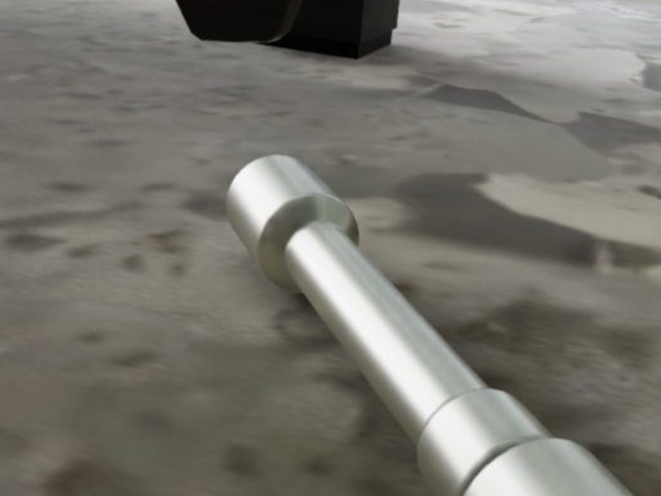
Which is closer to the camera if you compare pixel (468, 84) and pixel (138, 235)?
Pixel (138, 235) is the nearer one.
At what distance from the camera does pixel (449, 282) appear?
About 22.2 cm.
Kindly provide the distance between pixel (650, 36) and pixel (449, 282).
approx 42.4 cm
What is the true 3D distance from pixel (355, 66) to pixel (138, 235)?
I get 22.1 cm.
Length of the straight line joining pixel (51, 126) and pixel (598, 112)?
Just about 20.4 cm.
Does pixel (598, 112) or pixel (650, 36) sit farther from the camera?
I think pixel (650, 36).
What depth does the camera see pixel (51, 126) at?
Its depth is about 31.1 cm.
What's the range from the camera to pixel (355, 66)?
I'd say 43.5 cm.
